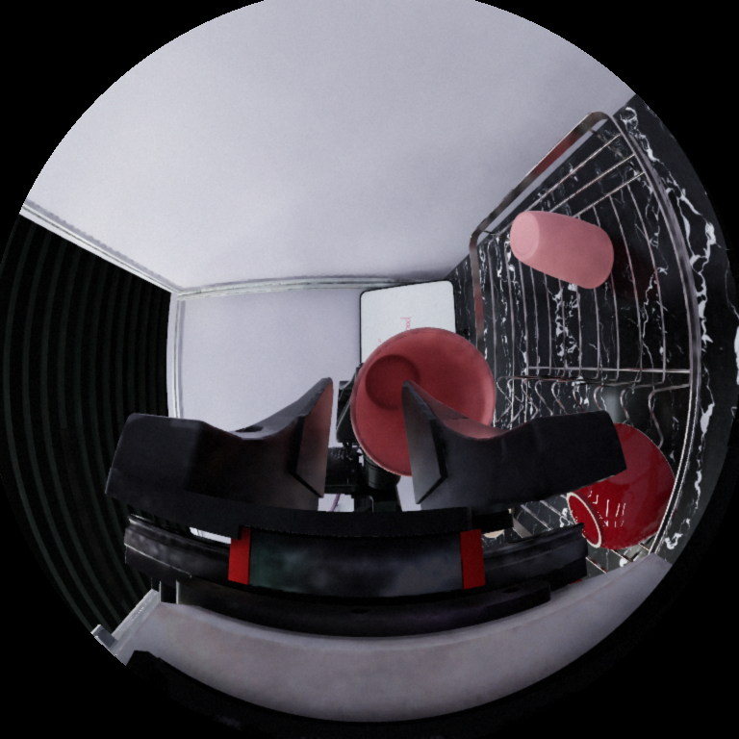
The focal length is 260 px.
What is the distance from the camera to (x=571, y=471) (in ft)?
0.098

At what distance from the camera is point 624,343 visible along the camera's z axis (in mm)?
197

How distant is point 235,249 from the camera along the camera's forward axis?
0.559 metres

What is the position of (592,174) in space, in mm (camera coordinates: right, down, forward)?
(285, -249, 184)

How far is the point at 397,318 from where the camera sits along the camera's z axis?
2.482ft

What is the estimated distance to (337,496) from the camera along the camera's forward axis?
39.7cm

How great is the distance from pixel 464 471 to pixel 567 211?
40.6cm

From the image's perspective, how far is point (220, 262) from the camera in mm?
613

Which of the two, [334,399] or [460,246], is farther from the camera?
[334,399]

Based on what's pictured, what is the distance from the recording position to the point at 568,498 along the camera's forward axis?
0.549 feet

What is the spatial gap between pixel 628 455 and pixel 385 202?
50.8 cm

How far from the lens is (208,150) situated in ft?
0.770

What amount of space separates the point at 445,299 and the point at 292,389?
530 millimetres

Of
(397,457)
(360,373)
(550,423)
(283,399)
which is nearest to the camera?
(550,423)

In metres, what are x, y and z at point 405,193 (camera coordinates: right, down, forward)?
(0.064, -0.312, 0.396)

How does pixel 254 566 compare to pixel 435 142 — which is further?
pixel 435 142

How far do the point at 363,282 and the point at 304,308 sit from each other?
20.3 centimetres
